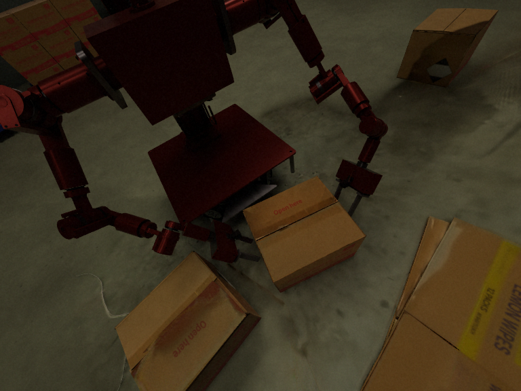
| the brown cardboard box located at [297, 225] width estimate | 337 mm |
